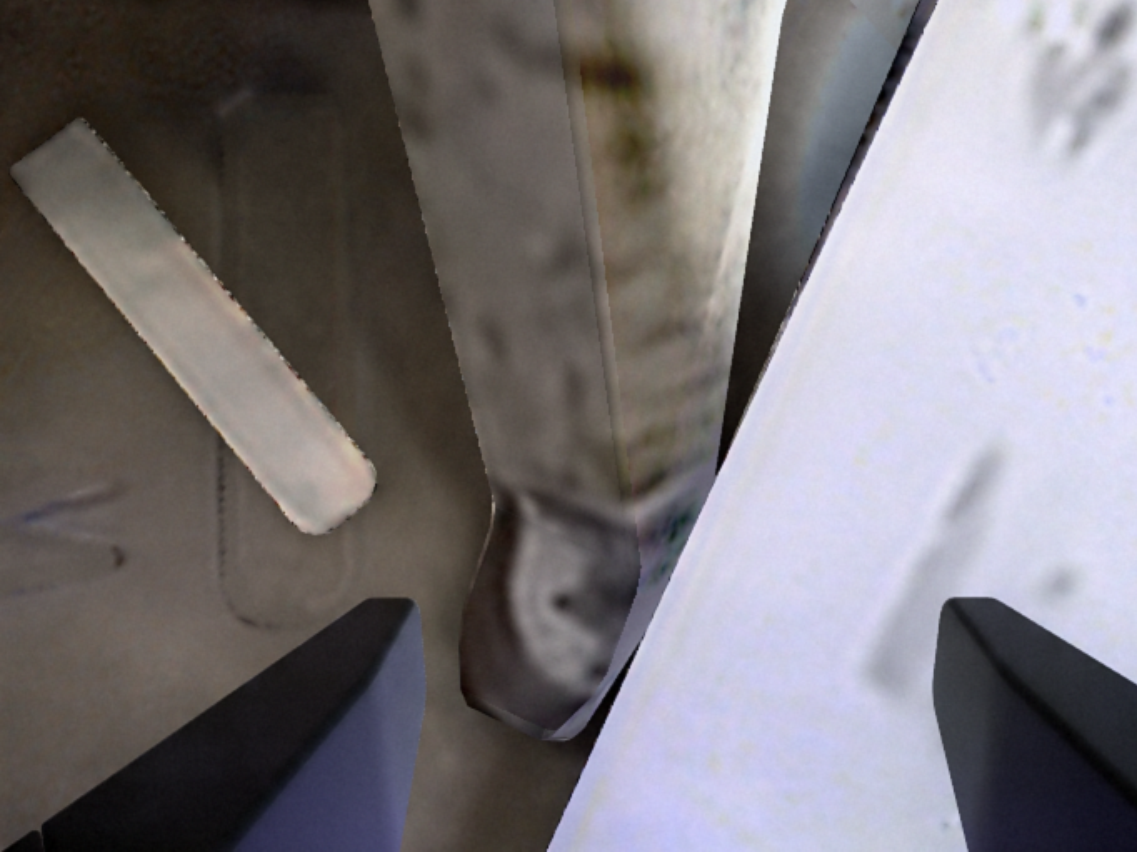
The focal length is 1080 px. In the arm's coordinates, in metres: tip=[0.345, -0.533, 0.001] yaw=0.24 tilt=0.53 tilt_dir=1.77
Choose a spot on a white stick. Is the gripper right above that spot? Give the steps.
White stick: at (317, 446)
Spot straight below the gripper: (655, 618)
Offset right in the picture ≈ -0.062 m
Offset up in the picture ≈ 0.030 m
Picture right, in the arm's axes = (cos(yaw), sin(yaw)) = (cos(0.24), sin(0.24)) = (0.971, 0.238)
Picture up, in the arm's axes = (-sin(yaw), cos(yaw)) = (-0.238, 0.971)
Move = offset right × picture right + offset up × picture up = -0.062 × (0.971, 0.238) + 0.030 × (-0.238, 0.971) = (-0.067, 0.014) m
Goal = tip + move = (0.345, -0.533) + (-0.067, 0.014) = (0.278, -0.519) m
Distance to move = √((-0.067)² + 0.014²) = 0.068 m
Lined up (within 0.02 m)? 0.068 ≥ 0.02, so no
